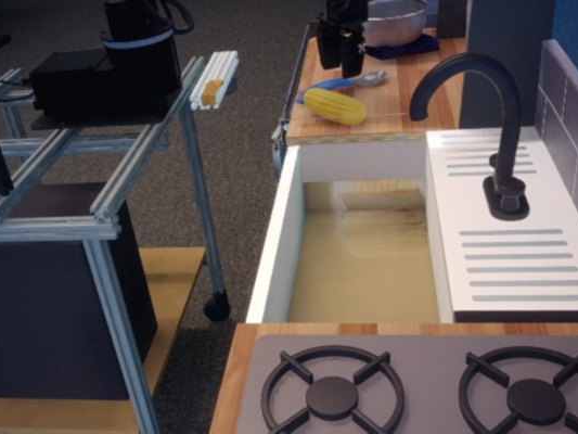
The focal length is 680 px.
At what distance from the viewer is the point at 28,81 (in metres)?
0.923

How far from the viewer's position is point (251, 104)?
2.301 metres

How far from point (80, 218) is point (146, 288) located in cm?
30.1

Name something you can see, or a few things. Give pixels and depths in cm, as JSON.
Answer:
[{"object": "spoon", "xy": [380, 77], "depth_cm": 91.7}]

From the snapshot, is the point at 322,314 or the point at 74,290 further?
the point at 74,290

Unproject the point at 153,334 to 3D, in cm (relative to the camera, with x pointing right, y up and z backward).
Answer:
(-21.0, -18.2, -104.3)

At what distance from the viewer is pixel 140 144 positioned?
85.0cm

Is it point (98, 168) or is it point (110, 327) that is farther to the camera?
point (98, 168)

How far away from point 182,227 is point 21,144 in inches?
29.29

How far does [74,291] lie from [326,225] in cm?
32.6

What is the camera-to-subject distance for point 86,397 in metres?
0.944

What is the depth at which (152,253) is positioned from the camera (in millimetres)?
1260

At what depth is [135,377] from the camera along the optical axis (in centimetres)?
84.0

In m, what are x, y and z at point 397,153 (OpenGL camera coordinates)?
(0.126, 0.074, -0.792)

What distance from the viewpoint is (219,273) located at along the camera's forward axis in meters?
1.268

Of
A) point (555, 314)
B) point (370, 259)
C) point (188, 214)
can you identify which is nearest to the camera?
point (555, 314)

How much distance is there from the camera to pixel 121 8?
832mm

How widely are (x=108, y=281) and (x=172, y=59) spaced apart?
32.4cm
